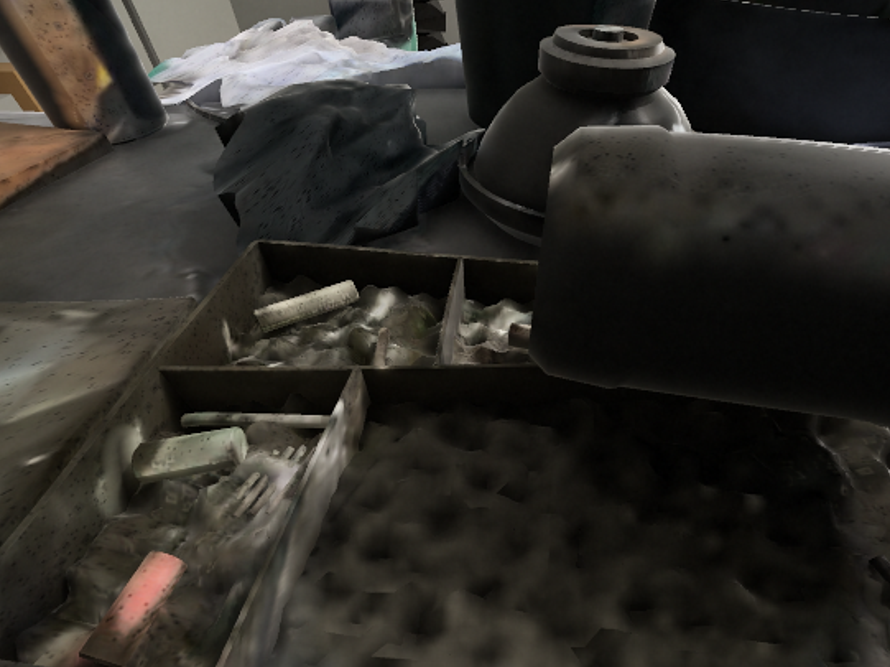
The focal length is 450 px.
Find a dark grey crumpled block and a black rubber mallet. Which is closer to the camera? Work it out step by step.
Dark grey crumpled block: at (339, 190), depth ≈ 27.4 cm
Black rubber mallet: at (829, 312), depth ≈ 9.0 cm
Depths: 9.0 < 27.4
Closer to the camera: black rubber mallet
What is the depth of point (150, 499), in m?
0.145
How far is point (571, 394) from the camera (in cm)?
16.6
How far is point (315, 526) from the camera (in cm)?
13.4
